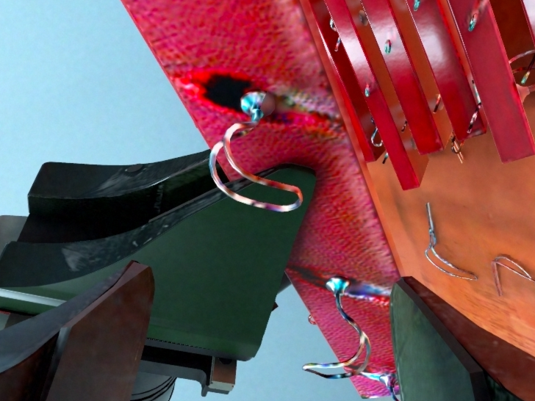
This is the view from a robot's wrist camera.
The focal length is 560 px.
Operator: Question for the scene: gripper goes 8.1 centimetres ahead in its facing direction — is the silver wire hook located at (431, 241) still beyond it?
Robot: yes
Operator: How far am I from the hook located at (492, 264), measured at the fingertips? Use centimeters. A rough figure will do. Write numbers in words.
Robot: thirty centimetres
Operator: Depth to the spot at pixel (213, 139), please. Use centimeters. A rough figure will do. Write numbers in words.
Robot: seventeen centimetres
